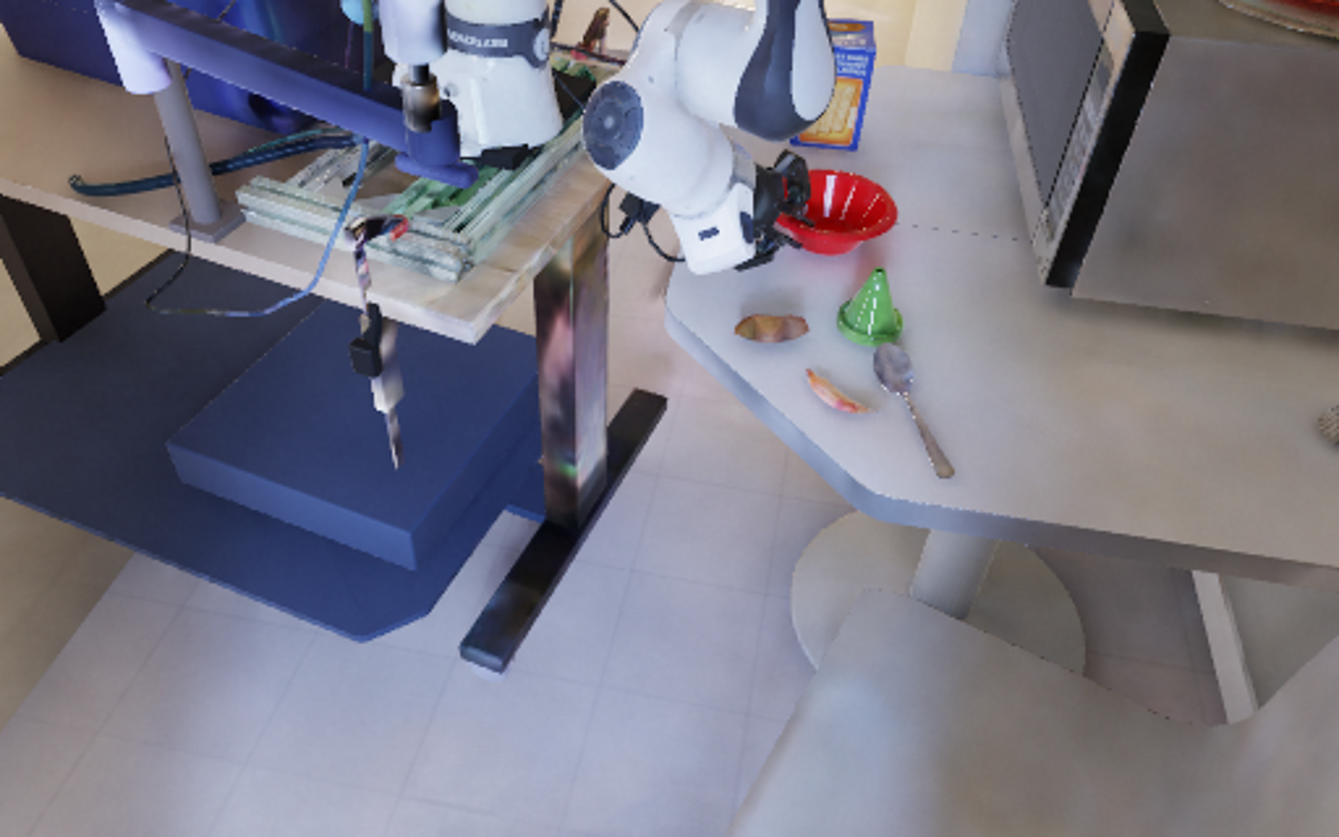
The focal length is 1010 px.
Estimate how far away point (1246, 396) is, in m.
1.003
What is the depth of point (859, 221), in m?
1.182
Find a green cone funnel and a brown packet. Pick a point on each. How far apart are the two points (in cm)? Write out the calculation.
Green cone funnel: at (864, 325), depth ~ 102.7 cm
Brown packet: at (770, 325), depth ~ 101.4 cm
Difference across the image ~ 9.6 cm
Depth difference = 102.7 - 101.4 = 1.3 cm
Total distance = sqrt(difference across the image**2 + depth difference**2) = sqrt(9.6**2 + 1.3**2) = 9.7 cm
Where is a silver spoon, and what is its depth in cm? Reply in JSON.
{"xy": [887, 359], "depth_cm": 99.5}
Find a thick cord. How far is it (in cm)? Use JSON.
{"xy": [223, 163], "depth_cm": 112.8}
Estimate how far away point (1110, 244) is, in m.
1.025
